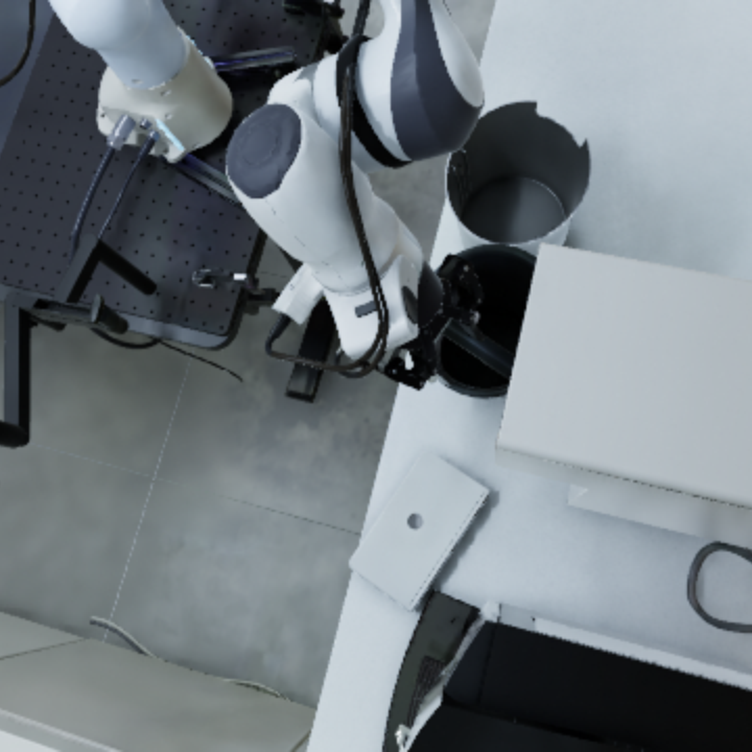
> Does the grey rectangular slab at x=402, y=575 have a width larger than 1.5 inches? (Y/N)
Y
> Along whichever side is longest, how long is the grey rectangular slab at x=402, y=575, in inches?
6.8
> Give me the depth of the black coffee machine at x=623, y=707. Report lengths in inches.
23.5
